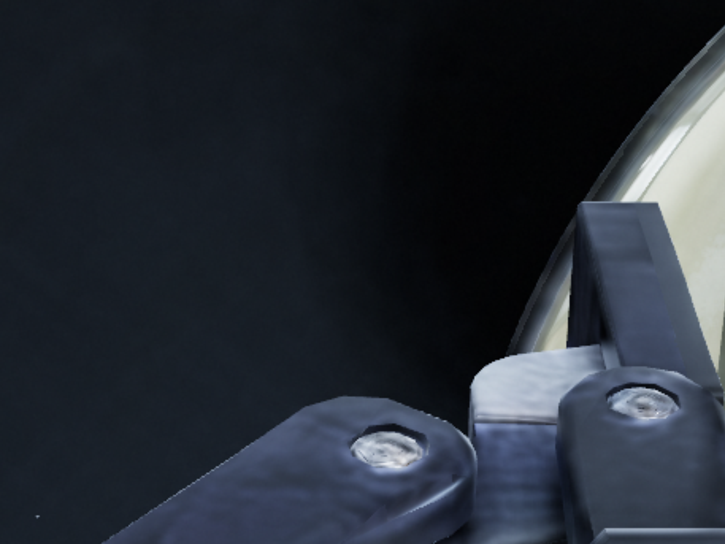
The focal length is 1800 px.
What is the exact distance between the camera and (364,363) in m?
0.278

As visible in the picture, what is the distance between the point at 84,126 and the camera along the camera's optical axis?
10.10 inches

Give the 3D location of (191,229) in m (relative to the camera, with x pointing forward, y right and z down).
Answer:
(0.265, -0.025, -0.006)

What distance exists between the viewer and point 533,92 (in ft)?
0.865

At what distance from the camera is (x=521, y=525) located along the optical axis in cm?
12.4

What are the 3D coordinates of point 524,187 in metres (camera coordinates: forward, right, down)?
(0.270, 0.024, -0.013)

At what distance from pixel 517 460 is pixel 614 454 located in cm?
1.2

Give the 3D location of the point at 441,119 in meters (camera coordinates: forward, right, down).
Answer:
(0.263, 0.012, -0.022)

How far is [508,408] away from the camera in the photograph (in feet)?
0.450

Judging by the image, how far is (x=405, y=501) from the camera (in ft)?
0.382

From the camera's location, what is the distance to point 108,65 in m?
0.254

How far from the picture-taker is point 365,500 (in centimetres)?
11.6

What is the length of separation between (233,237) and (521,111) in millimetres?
46

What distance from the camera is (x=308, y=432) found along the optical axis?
123 millimetres
